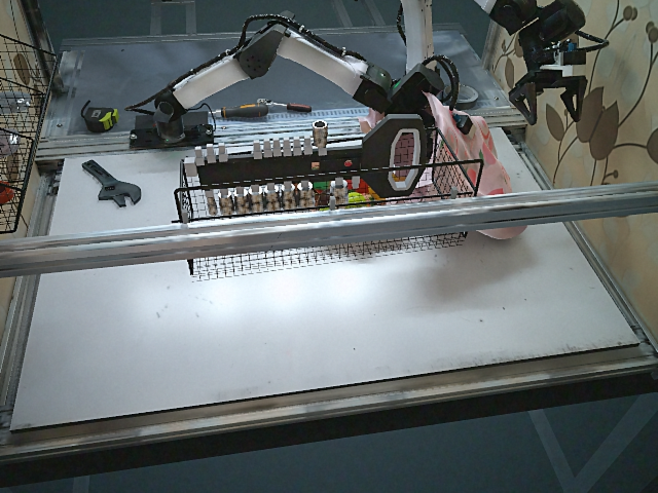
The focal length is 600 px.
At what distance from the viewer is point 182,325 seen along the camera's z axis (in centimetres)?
108.6

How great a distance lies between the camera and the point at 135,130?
1.472m

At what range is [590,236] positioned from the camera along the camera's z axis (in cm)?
135.2

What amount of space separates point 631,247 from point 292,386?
742mm

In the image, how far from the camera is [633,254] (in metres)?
1.210

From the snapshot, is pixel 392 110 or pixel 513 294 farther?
pixel 392 110

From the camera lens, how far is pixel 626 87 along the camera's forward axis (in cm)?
118.2

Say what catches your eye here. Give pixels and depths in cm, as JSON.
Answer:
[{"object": "dark grey wrench", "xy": [118, 194], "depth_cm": 131.0}, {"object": "black wire basket", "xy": [185, 212], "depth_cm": 66.7}]

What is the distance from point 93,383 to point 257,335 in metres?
0.284

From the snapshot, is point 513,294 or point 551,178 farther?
point 551,178

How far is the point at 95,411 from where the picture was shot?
0.961 m

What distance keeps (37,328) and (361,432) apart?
1.970ft

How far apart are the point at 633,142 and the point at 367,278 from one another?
58.6 cm

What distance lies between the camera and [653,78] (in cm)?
110.8

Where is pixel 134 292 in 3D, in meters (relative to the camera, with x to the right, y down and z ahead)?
(-0.368, 0.086, 1.134)

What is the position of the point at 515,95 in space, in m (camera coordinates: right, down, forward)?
(0.372, -0.302, 1.196)

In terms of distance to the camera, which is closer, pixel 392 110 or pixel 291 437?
pixel 291 437

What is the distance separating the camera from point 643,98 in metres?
1.139
